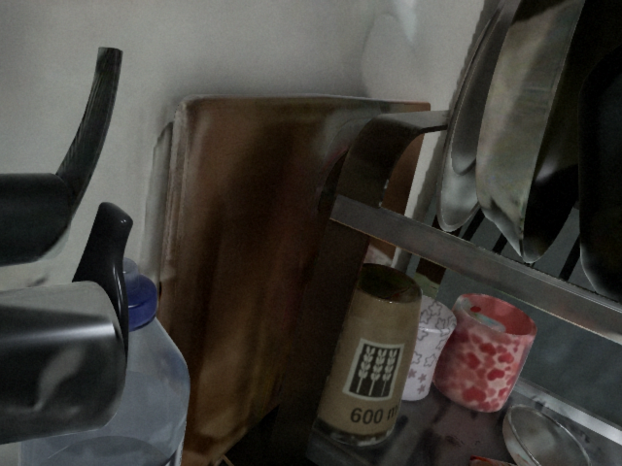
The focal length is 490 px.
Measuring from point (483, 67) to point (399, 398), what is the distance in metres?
0.266

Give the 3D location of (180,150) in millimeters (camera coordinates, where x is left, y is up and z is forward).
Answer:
(66, 41, 247)

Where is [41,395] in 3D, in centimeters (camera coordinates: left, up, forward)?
(5.1, -3.1, 9.1)

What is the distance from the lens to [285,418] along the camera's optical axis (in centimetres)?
38.9

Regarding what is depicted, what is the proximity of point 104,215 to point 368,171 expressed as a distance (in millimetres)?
214

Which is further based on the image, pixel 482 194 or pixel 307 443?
pixel 307 443

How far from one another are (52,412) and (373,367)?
1.019ft

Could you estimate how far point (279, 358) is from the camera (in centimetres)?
42.9

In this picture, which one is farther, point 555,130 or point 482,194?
point 555,130

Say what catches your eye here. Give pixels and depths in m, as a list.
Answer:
- red patterned mug (492,372): 0.460 m

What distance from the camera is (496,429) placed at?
18.11 inches

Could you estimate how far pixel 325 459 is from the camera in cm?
38.3

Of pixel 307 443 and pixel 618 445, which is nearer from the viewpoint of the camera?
pixel 307 443

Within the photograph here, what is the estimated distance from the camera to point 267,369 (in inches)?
16.38

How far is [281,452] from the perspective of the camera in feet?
1.311

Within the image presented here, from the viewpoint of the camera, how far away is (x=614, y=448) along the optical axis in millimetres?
476

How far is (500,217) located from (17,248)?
0.278 metres

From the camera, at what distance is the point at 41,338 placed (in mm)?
92
